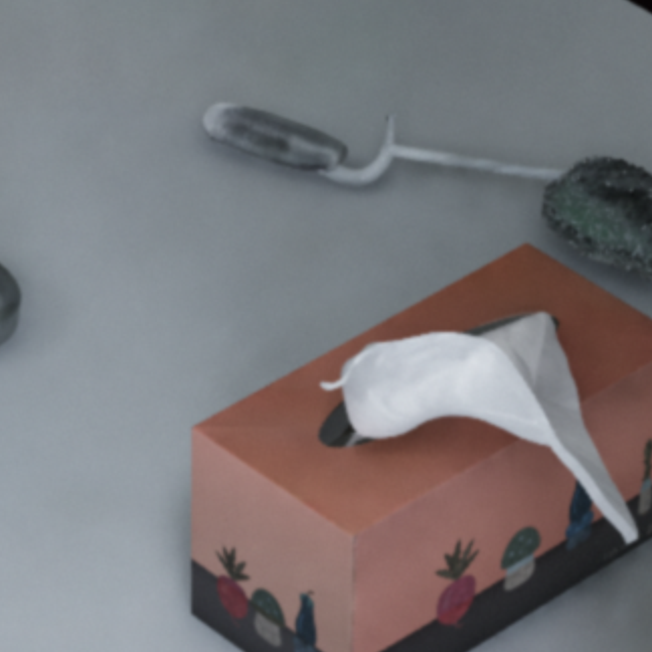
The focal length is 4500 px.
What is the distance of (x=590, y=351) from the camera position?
2.26 m

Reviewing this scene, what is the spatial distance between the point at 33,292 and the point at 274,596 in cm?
35.0

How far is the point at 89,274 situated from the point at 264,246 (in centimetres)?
10.2

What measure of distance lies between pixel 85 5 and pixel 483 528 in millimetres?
638

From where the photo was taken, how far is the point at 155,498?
7.731 feet

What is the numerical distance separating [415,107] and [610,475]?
437 mm

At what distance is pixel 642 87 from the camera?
2677 millimetres

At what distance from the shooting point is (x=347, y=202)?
2.58 m

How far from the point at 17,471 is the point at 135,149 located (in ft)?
1.00

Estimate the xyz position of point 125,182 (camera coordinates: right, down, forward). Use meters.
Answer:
(-0.115, -0.083, 2.588)

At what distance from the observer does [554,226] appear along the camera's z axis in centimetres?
252.4

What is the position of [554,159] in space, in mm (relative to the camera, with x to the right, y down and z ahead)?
(133, -97, 2614)

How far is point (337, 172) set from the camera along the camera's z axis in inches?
101.85

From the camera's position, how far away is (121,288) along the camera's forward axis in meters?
2.50

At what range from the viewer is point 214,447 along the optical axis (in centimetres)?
220.2

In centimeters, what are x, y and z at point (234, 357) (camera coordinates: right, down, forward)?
(-5.0, 1.7, 245.6)

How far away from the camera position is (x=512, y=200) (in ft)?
8.47

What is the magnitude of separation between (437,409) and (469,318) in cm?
16.6
